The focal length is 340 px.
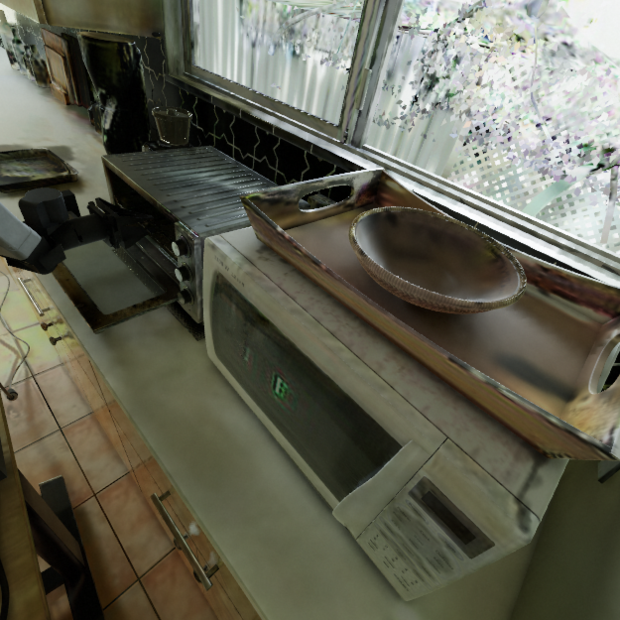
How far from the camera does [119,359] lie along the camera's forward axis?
682 mm

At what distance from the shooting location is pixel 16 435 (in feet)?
4.592

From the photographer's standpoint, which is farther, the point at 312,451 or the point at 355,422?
the point at 312,451

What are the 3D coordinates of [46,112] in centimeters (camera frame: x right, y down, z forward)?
(-130.6, -97.8, 166.1)

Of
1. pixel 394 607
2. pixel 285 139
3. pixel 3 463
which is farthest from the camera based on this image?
pixel 285 139

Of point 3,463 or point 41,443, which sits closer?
point 3,463

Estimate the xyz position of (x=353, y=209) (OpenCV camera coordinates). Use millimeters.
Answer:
(87, -199, 671)

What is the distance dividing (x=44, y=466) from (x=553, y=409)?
172.0cm

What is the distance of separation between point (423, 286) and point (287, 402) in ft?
0.852

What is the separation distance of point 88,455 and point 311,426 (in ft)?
4.537

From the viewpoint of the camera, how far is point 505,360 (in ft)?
1.366

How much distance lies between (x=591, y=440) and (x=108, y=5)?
59.00 inches

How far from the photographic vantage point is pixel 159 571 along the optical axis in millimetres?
1158

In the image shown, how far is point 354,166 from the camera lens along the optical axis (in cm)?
82.7

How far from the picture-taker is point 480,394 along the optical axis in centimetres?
34.2

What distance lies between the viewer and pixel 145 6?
41.91 inches

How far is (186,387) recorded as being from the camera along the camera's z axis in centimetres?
66.2
